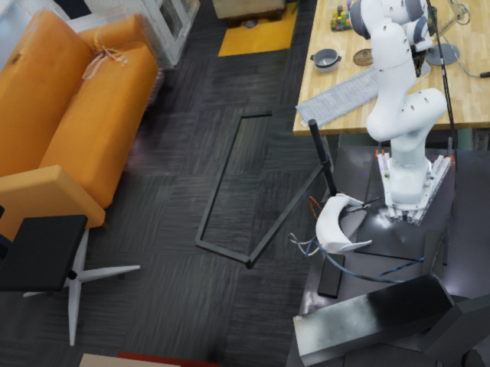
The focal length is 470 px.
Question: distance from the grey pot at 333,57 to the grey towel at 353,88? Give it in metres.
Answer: The estimated distance from the grey towel at 353,88 to the grey pot at 333,57 is 0.26 m.

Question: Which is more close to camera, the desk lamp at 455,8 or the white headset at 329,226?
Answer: Between the desk lamp at 455,8 and the white headset at 329,226, the one more in the foreground is the white headset.

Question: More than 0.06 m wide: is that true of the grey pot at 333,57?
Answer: yes

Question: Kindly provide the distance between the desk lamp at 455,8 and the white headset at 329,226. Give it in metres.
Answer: The actual distance between the desk lamp at 455,8 and the white headset at 329,226 is close to 1.09 m.

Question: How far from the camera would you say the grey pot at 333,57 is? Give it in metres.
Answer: The grey pot at 333,57 sits 2.41 m from the camera.

